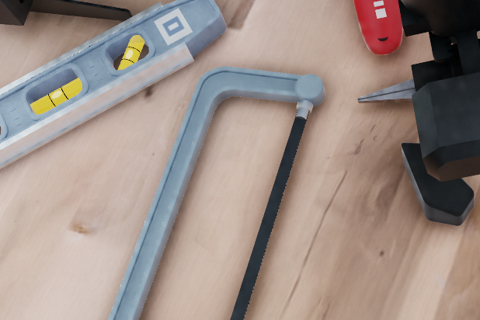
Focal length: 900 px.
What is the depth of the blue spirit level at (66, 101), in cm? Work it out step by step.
Physical size ≈ 4.5 cm
Opposite edges: (45, 63), (79, 124)
Size in pixels = √((79 − 45)² + (124 − 63)²) = 70 px
Depth = focal length × physical size ÷ size in pixels = 900 × 4.5 ÷ 70 = 57.9 cm
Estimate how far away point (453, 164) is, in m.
0.407
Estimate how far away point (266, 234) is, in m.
0.510
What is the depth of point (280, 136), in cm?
54.7
